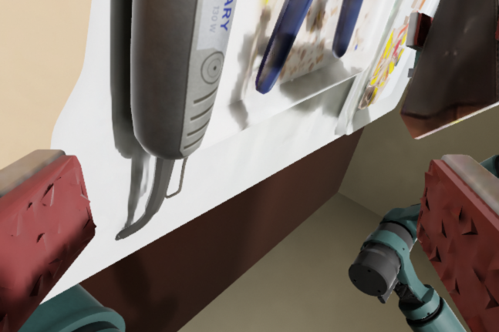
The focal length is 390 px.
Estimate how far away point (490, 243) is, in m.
0.05
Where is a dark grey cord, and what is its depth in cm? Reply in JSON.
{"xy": [150, 206], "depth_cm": 25.1}
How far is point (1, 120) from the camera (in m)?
0.16
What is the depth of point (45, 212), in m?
0.06
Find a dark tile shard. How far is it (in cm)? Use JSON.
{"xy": [457, 70], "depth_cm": 20.9}
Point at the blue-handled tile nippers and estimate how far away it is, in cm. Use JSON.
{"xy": [268, 72], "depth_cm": 29.7}
